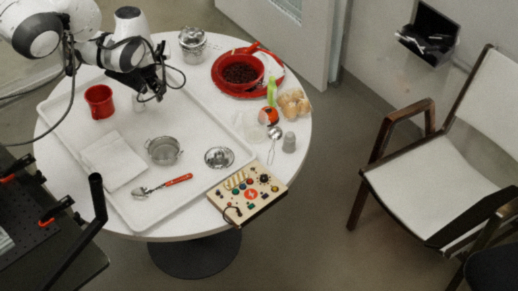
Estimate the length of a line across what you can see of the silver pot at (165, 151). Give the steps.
Real size ≈ 10.0 cm
Edge pixels: (150, 156), (178, 141)
Apparent size = √((178 - 150)² + (156 - 141)²) = 32 px
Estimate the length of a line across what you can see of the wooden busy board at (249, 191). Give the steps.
Real size ≈ 19.9 cm
Edge pixels: (220, 213), (273, 174)
Apparent size = √((273 - 220)² + (213 - 174)²) = 66 px
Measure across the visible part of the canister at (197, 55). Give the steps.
Real size ≈ 8.8 cm
Edge pixels: (182, 54), (207, 56)
Apparent size = √((207 - 182)² + (56 - 54)²) = 25 px
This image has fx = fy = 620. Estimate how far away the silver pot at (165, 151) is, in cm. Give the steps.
Distance from the camera = focal length × real size / apparent size = 620 × 10.0 / 32 = 193.8 cm
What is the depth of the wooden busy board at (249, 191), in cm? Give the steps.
Distance from the camera = focal length × real size / apparent size = 620 × 19.9 / 66 = 186.9 cm
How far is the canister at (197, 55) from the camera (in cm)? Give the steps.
Distance from the camera = focal length × real size / apparent size = 620 × 8.8 / 25 = 218.2 cm
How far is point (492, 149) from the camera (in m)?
2.522
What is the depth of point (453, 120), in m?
2.397
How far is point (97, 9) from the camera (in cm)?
144.3
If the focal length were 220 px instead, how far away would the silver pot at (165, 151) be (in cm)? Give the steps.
Distance from the camera = focal length × real size / apparent size = 220 × 10.0 / 32 = 68.8 cm
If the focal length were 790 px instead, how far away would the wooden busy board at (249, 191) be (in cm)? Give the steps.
Distance from the camera = focal length × real size / apparent size = 790 × 19.9 / 66 = 238.2 cm
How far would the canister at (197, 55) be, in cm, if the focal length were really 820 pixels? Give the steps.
Distance from the camera = focal length × real size / apparent size = 820 × 8.8 / 25 = 288.6 cm
